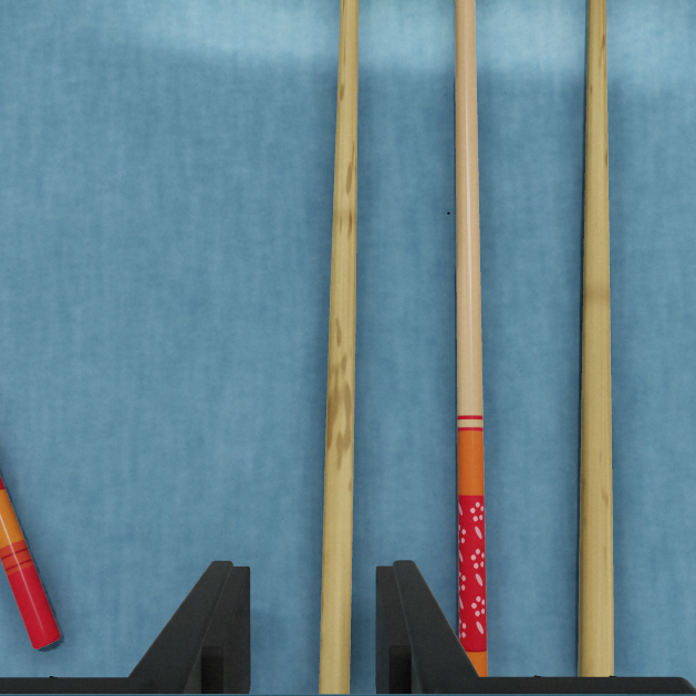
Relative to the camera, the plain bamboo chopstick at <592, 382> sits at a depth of 0.20 meters.
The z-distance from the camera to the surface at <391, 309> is 0.21 meters.
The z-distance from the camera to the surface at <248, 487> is 0.21 meters.
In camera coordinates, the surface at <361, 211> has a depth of 0.22 meters.
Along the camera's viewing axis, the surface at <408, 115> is 0.22 meters out.
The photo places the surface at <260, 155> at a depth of 0.22 meters.
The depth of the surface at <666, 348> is 0.21 meters.
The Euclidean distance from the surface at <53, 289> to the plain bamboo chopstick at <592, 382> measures 0.12 meters.
